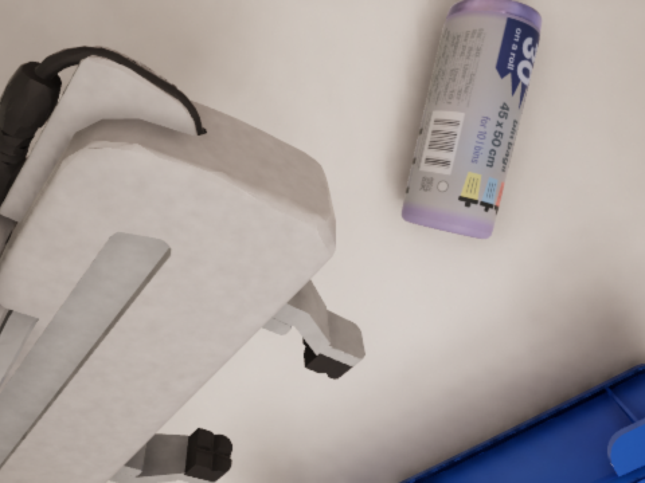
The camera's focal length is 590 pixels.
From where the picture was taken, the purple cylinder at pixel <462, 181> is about 0.274 m away.
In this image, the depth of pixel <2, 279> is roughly 0.164 m.
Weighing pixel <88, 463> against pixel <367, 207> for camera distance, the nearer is pixel <88, 463>.
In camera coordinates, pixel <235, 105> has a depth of 0.351 m.
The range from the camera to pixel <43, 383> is 0.197 m.
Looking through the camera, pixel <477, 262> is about 0.319 m away.
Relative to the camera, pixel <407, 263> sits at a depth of 0.328 m.
